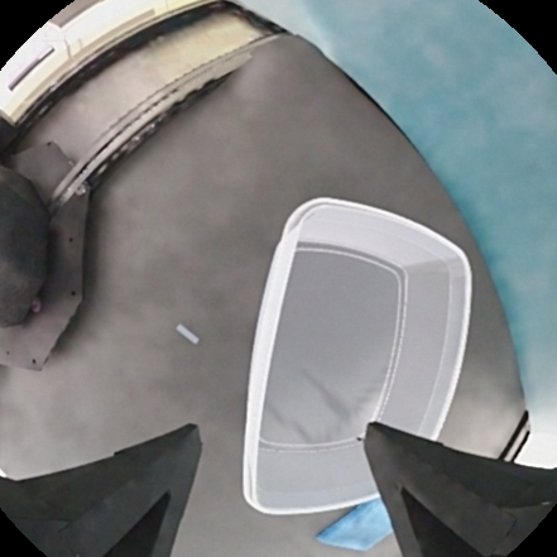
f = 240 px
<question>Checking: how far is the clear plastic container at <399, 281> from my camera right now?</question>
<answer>21.1 cm</answer>
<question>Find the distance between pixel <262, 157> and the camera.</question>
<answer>18.7 cm</answer>
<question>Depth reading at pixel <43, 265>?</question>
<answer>12.4 cm</answer>
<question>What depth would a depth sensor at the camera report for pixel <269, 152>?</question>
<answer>18.9 cm</answer>
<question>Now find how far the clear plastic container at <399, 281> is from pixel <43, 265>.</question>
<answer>30.7 cm</answer>
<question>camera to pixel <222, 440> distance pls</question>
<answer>17.3 cm</answer>
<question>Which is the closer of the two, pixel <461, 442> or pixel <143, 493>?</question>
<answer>Pixel <143, 493></answer>
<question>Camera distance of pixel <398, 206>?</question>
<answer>21.6 cm</answer>
